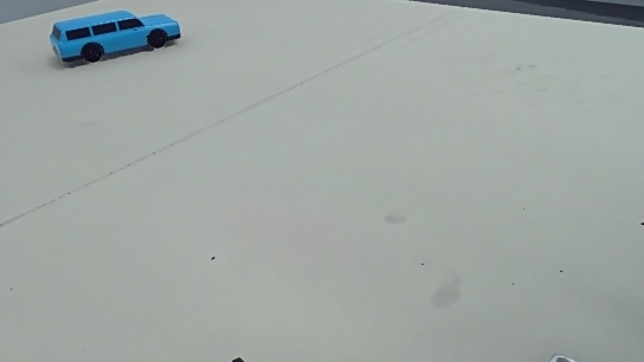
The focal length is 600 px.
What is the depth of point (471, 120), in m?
0.361
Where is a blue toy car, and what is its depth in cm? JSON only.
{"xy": [71, 45], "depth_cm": 48.6}
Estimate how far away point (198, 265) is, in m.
0.249
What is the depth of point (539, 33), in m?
0.507
